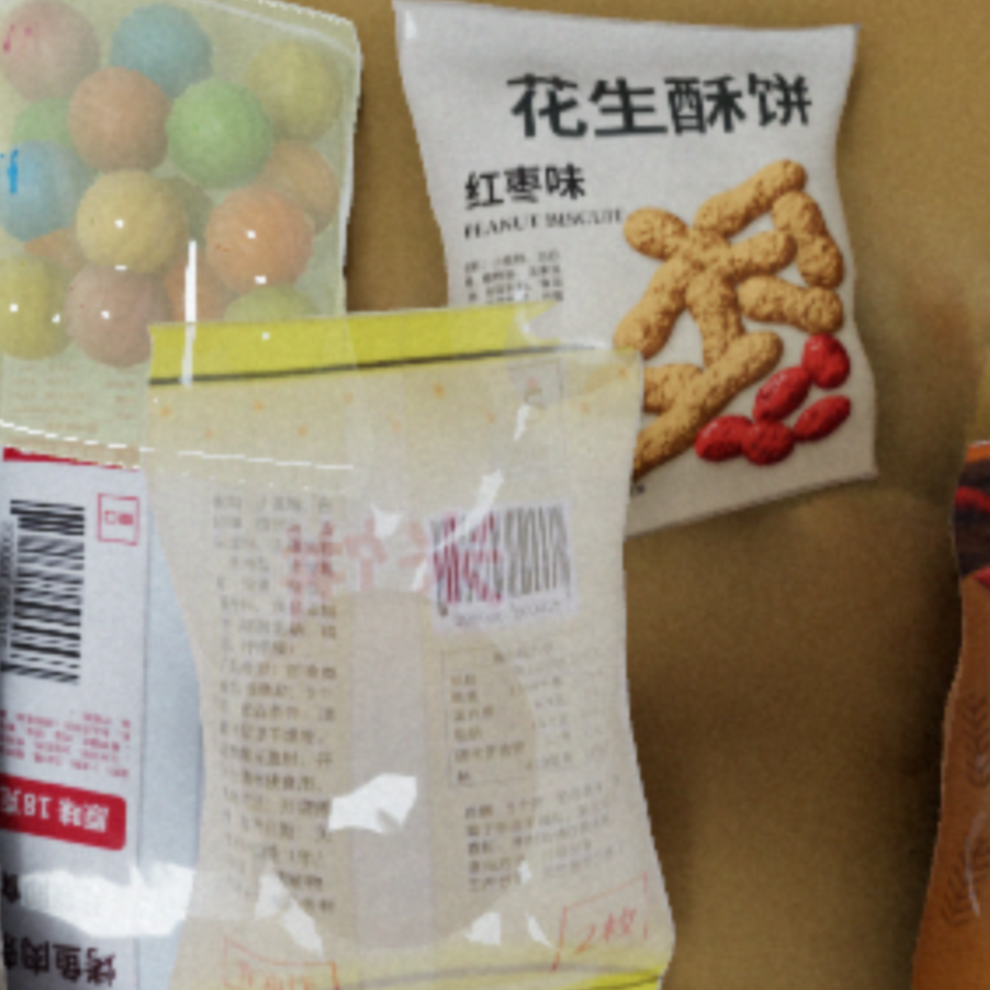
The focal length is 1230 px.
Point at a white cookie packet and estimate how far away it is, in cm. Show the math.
Pixel: (526, 176)
Edge pixels: (626, 21), (650, 535)
Size in the image = √((650 − 626)² + (535 − 21)²) = 515 px
Actual size ≈ 9.1 cm
Depth = focal length × actual size / size in the image = 1230 × 9.1 / 515 = 21.7 cm
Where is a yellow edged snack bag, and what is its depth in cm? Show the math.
Pixel: (302, 540)
Edge pixels: (199, 717), (626, 693)
Size in the image = √((626 − 199)² + (717 − 693)²) = 428 px
Actual size ≈ 6.6 cm
Depth = focal length × actual size / size in the image = 1230 × 6.6 / 428 = 19.0 cm
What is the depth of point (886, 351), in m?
0.227
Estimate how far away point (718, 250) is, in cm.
20.5
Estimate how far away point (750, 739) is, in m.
0.223
